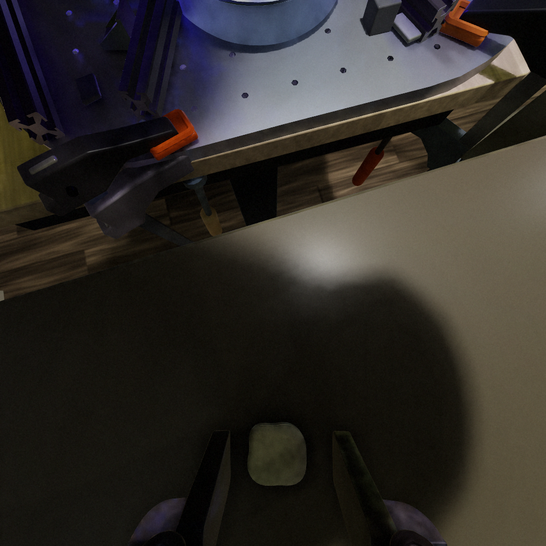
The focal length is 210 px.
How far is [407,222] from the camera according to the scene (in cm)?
11.2

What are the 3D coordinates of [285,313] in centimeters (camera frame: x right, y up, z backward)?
(0.6, -2.0, -10.6)

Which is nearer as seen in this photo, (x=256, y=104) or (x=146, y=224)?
(x=256, y=104)

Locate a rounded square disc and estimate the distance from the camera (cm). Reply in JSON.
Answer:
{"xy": [268, 467], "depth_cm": 9.1}

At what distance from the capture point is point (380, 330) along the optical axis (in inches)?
4.13

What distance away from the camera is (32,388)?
0.338 feet

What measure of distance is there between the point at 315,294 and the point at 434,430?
82 millimetres

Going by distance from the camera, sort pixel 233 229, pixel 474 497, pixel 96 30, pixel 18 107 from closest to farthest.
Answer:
pixel 474 497, pixel 18 107, pixel 96 30, pixel 233 229

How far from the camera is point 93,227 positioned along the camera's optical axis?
1076mm

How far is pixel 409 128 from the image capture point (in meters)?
0.223

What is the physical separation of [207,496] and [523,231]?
0.592 feet

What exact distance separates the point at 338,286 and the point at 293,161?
0.560ft

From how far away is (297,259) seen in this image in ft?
0.361

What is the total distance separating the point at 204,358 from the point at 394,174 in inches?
51.85

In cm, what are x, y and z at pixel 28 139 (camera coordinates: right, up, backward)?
(-20.1, 11.0, -17.4)

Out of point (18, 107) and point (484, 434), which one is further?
point (18, 107)

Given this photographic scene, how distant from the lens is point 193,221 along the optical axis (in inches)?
42.30

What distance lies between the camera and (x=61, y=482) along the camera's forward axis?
0.097m
